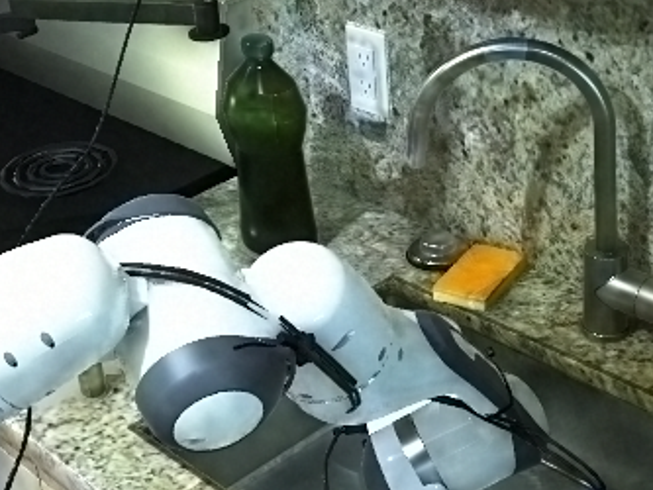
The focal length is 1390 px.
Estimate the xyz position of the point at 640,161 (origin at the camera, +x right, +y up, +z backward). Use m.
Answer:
(0.336, 0.090, -1.516)

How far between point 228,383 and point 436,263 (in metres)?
0.771

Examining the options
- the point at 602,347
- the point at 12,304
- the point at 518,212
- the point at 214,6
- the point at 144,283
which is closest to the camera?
the point at 12,304

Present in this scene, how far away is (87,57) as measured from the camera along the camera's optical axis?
2.137 metres

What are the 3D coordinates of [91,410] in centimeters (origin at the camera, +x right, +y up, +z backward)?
(-26.0, -18.3, -152.4)

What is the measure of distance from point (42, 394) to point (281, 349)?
0.580ft

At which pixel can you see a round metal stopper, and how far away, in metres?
(436, 255), 1.730 metres

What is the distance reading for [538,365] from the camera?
157.5 cm

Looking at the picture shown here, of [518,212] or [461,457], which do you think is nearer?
[461,457]

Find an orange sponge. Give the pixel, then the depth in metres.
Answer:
(483, 271), 1.679 metres

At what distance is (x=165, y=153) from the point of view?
6.734ft

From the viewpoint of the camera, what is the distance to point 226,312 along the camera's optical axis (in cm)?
101.1

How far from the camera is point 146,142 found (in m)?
2.095

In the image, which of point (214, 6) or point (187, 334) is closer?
point (187, 334)

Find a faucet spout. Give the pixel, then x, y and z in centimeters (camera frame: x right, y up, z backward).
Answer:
(602, 177), at (28.9, 7.1, -147.9)

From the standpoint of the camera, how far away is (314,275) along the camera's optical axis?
1065 mm

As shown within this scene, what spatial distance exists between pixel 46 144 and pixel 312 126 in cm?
46.2

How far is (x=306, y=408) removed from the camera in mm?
1150

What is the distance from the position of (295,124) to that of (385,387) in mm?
607

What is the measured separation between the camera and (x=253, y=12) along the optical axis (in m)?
1.908
